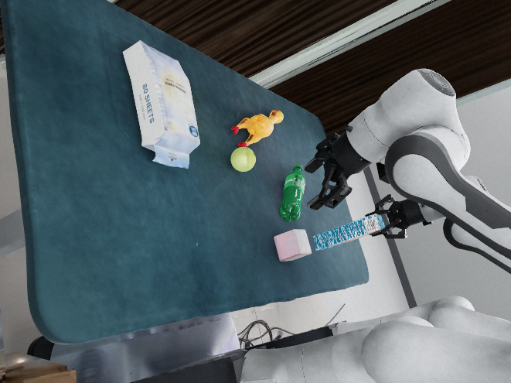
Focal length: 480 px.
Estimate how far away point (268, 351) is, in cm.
101.2
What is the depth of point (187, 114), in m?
1.037
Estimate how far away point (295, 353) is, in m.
0.961
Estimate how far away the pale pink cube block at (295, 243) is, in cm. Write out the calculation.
Physical size ≈ 9.5 cm
Endpoints: (276, 250), (308, 239)
Size in pixels = √((308 − 276)² + (250 − 239)²) = 34 px
Depth = focal length × physical size / size in pixels = 480 × 9.5 / 34 = 134.1 cm
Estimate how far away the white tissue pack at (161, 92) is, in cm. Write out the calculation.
Physical size ≈ 26.9 cm
Endpoints: (152, 47), (176, 167)
Size in pixels = √((176 − 152)² + (167 − 47)²) = 122 px
Depth = focal length × physical size / size in pixels = 480 × 26.9 / 122 = 105.8 cm
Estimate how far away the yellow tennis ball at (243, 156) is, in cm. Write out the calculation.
Physical size ≈ 6.5 cm
Endpoints: (243, 147), (243, 171)
Size in pixels = 171 − 147 = 24 px
Depth = focal length × physical size / size in pixels = 480 × 6.5 / 24 = 130.0 cm
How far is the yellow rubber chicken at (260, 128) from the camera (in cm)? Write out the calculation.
Physical size ≈ 7.1 cm
Endpoints: (254, 116), (264, 137)
Size in pixels = √((264 − 254)² + (137 − 116)²) = 23 px
Depth = focal length × physical size / size in pixels = 480 × 7.1 / 23 = 148.2 cm
